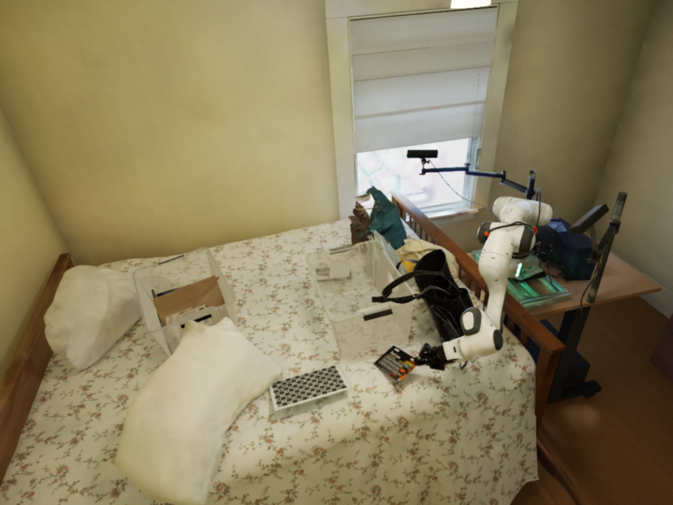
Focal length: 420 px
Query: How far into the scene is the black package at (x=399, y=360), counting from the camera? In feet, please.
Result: 5.7 feet.
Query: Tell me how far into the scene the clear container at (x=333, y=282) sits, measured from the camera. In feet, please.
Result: 7.3 feet.
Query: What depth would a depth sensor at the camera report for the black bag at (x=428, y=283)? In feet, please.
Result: 6.5 feet.
